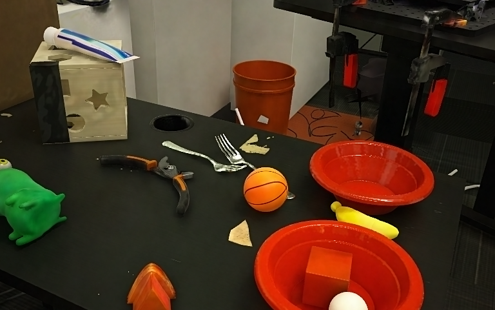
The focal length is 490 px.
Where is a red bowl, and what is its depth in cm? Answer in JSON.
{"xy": [365, 176], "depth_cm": 77.5}
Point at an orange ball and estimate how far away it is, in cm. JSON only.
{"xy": [269, 189], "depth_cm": 65.5}
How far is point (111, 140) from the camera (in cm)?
86.5
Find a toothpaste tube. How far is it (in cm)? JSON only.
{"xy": [94, 48], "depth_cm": 80.5}
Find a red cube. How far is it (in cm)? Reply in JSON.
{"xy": [324, 270], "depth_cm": 51.9}
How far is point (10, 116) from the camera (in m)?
0.94
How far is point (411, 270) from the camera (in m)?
0.52
